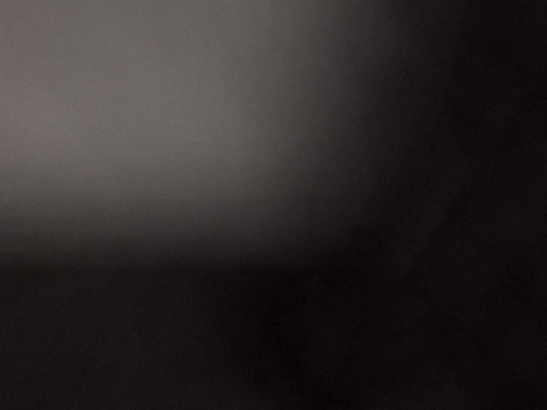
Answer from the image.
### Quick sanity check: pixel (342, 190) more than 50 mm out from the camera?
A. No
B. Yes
B.

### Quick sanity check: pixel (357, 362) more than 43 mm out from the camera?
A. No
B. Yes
B.

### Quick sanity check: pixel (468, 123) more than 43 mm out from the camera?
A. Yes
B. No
A.

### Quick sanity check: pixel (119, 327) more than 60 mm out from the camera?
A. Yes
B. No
A.

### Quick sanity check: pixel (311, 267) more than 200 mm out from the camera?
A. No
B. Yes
A.

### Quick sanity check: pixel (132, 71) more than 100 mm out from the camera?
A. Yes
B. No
B.

